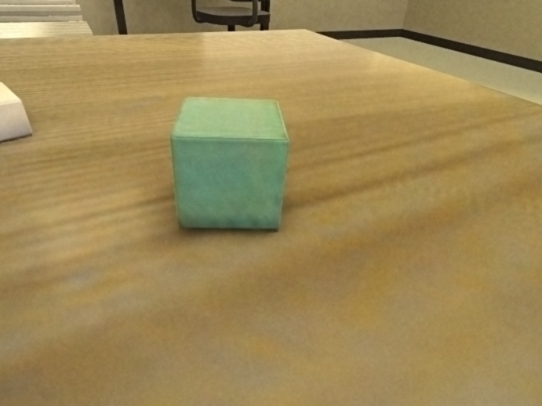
The real-world width of the green cube block located at (239, 140) is close to 3.0 cm.
